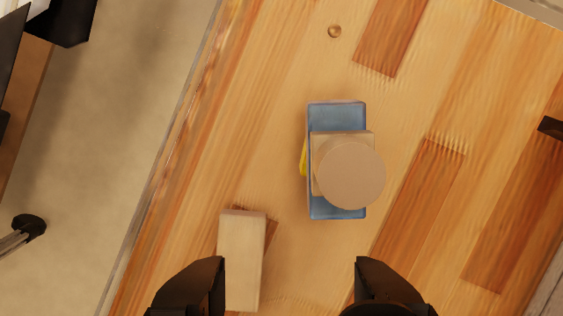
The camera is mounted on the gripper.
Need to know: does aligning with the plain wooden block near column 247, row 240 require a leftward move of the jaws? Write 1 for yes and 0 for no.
1
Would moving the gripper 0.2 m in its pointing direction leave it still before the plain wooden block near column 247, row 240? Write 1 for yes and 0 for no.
0
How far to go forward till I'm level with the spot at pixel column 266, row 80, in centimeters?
Approx. 12 cm.
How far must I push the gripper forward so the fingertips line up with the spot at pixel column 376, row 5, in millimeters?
Approx. 123 mm.
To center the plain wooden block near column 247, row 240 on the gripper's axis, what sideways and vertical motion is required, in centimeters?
2 cm left, 2 cm down.
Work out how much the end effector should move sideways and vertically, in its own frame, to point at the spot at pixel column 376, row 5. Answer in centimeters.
5 cm right, 12 cm up.
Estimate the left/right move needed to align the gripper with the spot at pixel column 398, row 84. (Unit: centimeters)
7 cm right.
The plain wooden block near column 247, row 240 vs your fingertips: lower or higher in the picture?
Higher.
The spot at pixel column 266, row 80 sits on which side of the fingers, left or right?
Left.
